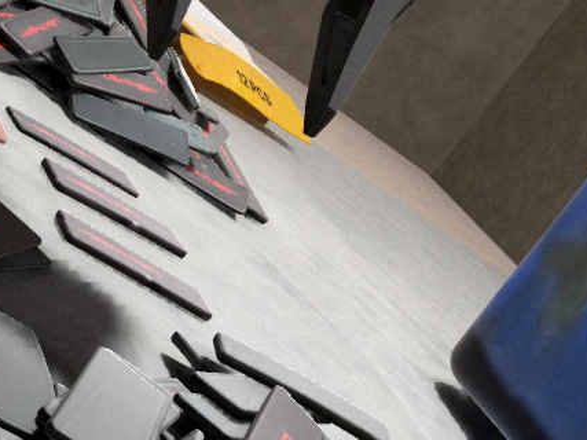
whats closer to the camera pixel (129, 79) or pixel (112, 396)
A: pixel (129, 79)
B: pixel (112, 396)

B

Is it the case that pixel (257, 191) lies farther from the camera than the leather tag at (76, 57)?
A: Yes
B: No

A

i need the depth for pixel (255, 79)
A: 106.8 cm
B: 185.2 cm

A

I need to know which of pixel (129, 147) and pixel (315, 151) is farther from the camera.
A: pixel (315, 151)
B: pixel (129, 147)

A

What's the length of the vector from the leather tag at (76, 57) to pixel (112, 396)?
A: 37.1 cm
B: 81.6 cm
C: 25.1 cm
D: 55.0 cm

A

